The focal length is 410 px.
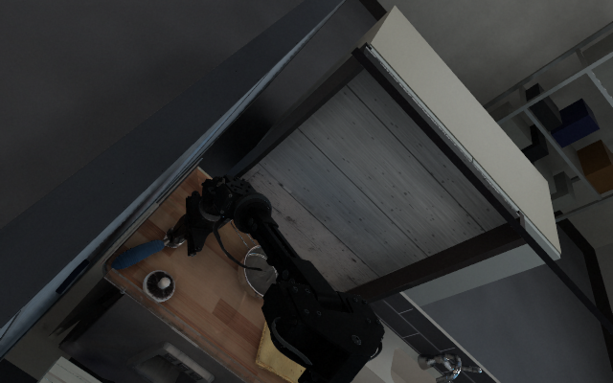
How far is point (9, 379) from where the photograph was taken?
854 mm

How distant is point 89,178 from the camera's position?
0.431 meters

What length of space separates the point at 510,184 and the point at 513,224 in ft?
2.649

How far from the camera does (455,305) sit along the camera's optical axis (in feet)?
6.777

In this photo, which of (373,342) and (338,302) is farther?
(338,302)

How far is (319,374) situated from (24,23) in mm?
1446

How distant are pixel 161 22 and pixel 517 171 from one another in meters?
1.457

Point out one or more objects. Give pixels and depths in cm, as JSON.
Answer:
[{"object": "blue handled spoon", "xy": [123, 258], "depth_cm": 58.4}]

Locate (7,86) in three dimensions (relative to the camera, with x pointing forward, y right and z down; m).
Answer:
(1.134, -0.827, -0.290)

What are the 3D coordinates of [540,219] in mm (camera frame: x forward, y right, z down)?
(1301, 742, 90)

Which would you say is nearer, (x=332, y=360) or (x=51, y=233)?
(x=332, y=360)

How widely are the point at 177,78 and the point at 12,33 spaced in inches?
20.28

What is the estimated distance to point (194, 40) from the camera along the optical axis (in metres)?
1.730

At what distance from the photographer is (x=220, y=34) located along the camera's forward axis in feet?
6.113

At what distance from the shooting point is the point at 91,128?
1.238 m

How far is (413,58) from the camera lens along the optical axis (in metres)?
1.236

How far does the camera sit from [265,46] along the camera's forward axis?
763mm

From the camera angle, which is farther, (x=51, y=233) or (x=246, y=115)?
(x=246, y=115)
